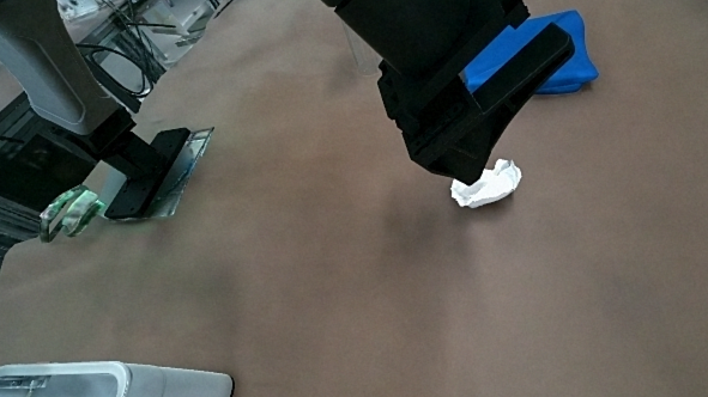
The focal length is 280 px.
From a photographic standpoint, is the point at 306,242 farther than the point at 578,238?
Yes

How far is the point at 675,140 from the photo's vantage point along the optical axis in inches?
11.17

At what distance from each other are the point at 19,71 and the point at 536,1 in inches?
30.58

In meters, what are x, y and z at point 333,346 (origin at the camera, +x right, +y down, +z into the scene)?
(-0.018, 0.157, 0.290)

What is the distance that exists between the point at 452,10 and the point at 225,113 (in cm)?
57.6

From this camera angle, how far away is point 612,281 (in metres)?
0.229

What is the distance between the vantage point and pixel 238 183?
48.9 cm

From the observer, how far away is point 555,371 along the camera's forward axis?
20.9 cm

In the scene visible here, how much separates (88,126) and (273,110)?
257mm

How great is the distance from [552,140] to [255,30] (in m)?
0.808

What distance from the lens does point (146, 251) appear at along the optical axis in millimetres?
464

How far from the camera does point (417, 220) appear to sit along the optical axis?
1.118ft

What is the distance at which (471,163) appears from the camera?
8.06 inches

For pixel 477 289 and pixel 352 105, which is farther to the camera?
pixel 352 105

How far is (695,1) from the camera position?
15.68 inches

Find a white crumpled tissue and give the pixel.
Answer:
[503,182]

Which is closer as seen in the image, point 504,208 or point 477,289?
point 477,289

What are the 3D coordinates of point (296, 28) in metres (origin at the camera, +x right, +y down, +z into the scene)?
(-0.132, -0.432, 0.773)
